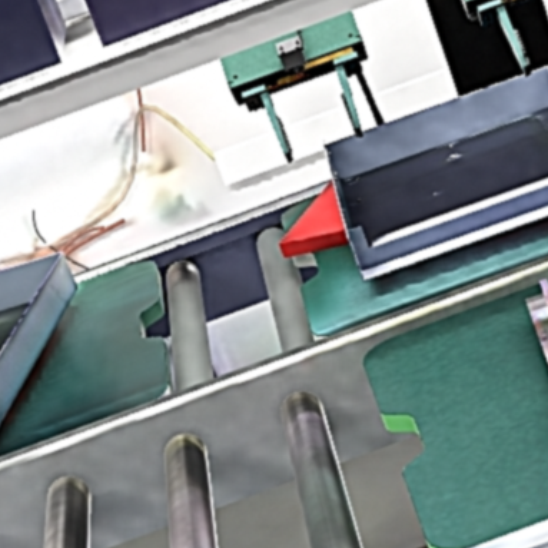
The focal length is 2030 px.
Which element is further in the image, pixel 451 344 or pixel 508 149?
pixel 508 149

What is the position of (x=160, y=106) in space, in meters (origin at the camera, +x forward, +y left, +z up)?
(3.747, 0.209, 0.310)

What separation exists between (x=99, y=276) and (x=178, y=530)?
29.01 inches

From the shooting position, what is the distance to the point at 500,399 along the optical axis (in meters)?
1.616

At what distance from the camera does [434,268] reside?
1.963 metres

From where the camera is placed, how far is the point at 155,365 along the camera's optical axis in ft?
6.509

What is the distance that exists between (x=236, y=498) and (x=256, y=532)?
5.144 ft

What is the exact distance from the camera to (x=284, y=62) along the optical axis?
210.9 centimetres

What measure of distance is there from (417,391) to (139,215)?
2155 millimetres

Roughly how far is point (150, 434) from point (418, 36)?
2018 mm

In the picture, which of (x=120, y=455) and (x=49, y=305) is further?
(x=49, y=305)

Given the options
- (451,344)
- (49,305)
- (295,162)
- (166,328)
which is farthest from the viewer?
(295,162)

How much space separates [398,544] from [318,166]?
0.875m

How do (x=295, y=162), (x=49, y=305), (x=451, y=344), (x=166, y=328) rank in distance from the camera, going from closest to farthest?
1. (x=451, y=344)
2. (x=49, y=305)
3. (x=166, y=328)
4. (x=295, y=162)

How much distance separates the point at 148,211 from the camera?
12.477 ft

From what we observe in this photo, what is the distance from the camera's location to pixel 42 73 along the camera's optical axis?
163.4 cm

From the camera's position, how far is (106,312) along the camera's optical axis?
86.69 inches

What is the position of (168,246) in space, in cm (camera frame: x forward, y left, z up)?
(236.4, 12.3, 3.2)

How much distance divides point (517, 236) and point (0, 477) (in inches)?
21.40

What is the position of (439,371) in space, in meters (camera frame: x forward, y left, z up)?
(1.715, -0.140, -0.082)

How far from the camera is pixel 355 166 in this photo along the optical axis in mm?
2285

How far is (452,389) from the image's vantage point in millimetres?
1668
